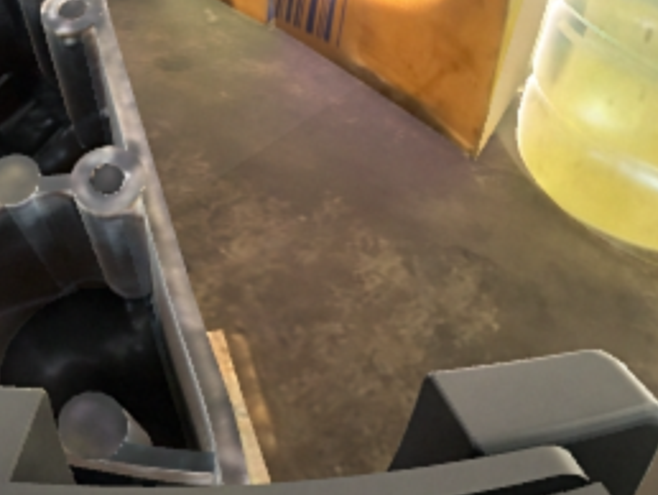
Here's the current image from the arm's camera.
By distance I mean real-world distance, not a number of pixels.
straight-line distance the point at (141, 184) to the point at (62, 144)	0.089 meters
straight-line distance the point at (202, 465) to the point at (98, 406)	0.027 meters
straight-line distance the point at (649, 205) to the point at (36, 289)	0.496 meters
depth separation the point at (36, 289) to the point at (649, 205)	0.318 meters
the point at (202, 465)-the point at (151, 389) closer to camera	The point at (202, 465)
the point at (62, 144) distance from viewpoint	0.222 meters
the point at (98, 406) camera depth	0.131 meters
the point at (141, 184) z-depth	0.155 meters
